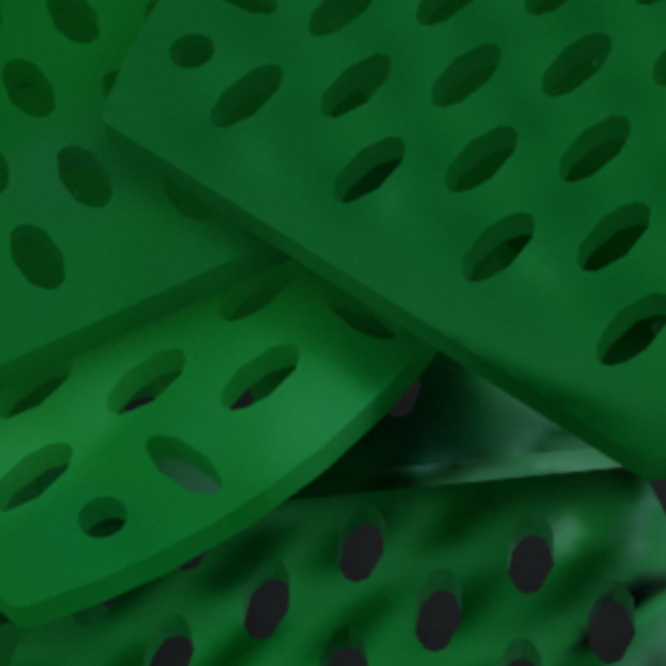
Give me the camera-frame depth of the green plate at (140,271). 238mm
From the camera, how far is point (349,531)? 238mm
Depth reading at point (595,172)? 240mm
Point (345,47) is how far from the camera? 246mm
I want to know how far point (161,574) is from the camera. 224mm
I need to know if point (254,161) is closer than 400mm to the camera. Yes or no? Yes
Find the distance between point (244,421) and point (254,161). 25mm
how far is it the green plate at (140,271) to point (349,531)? 30mm
